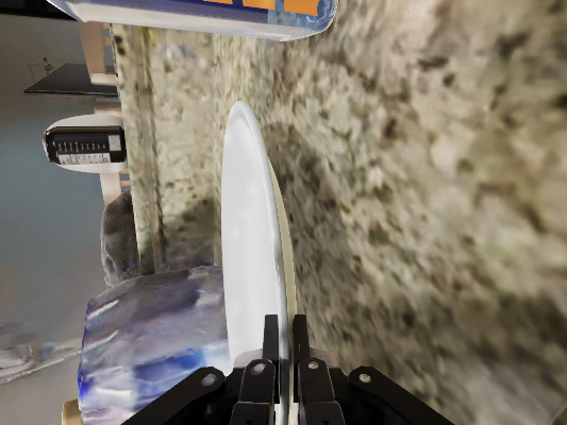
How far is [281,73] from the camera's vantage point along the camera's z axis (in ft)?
0.888

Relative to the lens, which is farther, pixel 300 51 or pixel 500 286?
pixel 300 51

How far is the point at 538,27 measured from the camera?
10.3 cm

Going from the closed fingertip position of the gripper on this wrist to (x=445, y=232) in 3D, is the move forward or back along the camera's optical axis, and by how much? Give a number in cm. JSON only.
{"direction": "back", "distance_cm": 4.0}

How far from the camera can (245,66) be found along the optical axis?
1.136ft

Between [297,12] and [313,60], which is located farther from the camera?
[313,60]

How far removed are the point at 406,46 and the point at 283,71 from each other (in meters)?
0.132

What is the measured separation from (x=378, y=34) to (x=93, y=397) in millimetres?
413

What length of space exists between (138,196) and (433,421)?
0.441m

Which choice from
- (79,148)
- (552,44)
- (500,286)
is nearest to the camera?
(552,44)

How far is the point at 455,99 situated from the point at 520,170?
3.7 centimetres

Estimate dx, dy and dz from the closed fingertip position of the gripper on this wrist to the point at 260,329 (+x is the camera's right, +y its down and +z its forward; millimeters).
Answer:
(-21, 35, 108)

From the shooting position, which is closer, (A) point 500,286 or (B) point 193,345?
(A) point 500,286

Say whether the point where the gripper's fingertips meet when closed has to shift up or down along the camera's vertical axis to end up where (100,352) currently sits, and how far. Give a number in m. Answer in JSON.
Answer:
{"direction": "down", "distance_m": 0.088}

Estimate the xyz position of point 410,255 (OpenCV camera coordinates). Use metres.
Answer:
(0.059, 0.020, 0.162)

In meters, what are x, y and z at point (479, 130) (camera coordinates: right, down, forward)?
(0.069, -0.029, 0.124)

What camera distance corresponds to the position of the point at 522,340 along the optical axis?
0.385 feet

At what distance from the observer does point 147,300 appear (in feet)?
1.488

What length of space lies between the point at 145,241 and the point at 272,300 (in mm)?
326

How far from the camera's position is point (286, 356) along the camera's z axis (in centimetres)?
14.6

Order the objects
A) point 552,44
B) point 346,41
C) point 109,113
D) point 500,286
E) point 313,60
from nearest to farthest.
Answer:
1. point 552,44
2. point 500,286
3. point 346,41
4. point 313,60
5. point 109,113

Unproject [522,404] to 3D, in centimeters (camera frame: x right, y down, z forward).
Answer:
(8.2, 6.5, 11.9)

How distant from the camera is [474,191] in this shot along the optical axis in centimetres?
12.8

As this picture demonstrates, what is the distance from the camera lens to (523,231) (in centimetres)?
11.3

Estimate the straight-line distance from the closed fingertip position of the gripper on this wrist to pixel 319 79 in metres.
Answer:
0.152

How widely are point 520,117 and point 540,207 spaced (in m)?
0.029

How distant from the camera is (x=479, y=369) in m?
0.134
